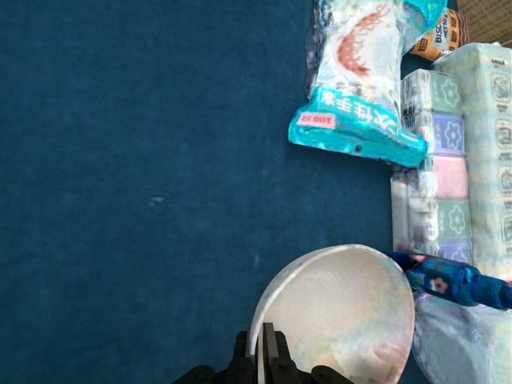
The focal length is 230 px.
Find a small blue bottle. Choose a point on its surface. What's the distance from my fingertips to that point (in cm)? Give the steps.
Where the fingertips would meet: at (260, 343), depth ≈ 14.4 cm
Small blue bottle: at (461, 279), depth ≈ 20.8 cm
Forward = object depth - fingertip depth = 20.8 - 14.4 = 6.4 cm
Right of the fingertips ≈ 18.7 cm
Down from the fingertips ≈ -1.6 cm
Straight-line distance = √(forward² + right² + down²) = √(6.4² + 18.7² + (-1.6)²) = 19.8 cm
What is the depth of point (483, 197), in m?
0.282
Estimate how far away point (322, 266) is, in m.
0.177
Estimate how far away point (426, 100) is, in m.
0.280
